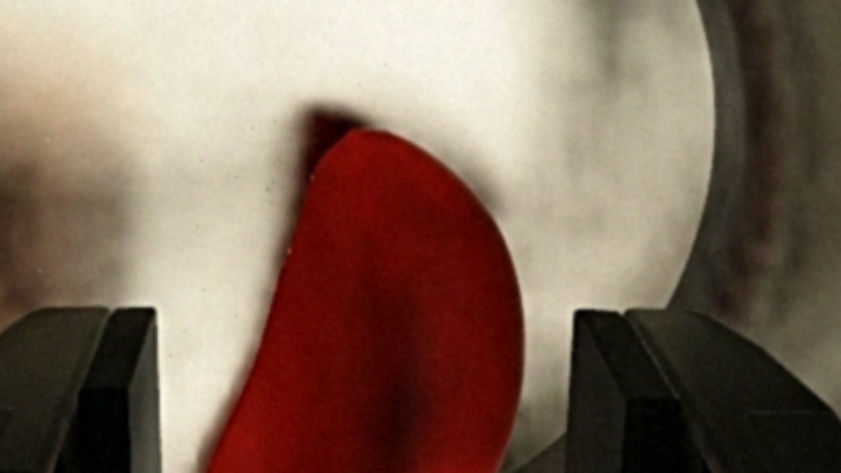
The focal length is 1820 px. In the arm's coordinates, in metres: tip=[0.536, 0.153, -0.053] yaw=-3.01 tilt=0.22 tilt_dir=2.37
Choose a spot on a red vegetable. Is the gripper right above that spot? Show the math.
Red vegetable: pixel (389, 289)
Spot straight below the gripper: (343, 340)
Error right in the image ≈ 0.003 m
Error up in the image ≈ 0.010 m
Image right, in the arm's axes = (cos(yaw), sin(yaw)) = (cos(-3.01), sin(-3.01)) = (-0.991, -0.131)
Image up, in the arm's axes = (-sin(yaw), cos(yaw)) = (0.131, -0.991)
Move = error right × image right + error up × image up = 0.003 × (-0.991, -0.131) + 0.010 × (0.131, -0.991) = (-0.002, -0.010) m
New position = tip + move = (0.536, 0.153) + (-0.002, -0.010) = (0.534, 0.143) m
Length of the move = √((-0.002)² + (-0.010)²) = 0.010 m
Lined up (within 0.02 m)? 0.010 < 0.02, so yes
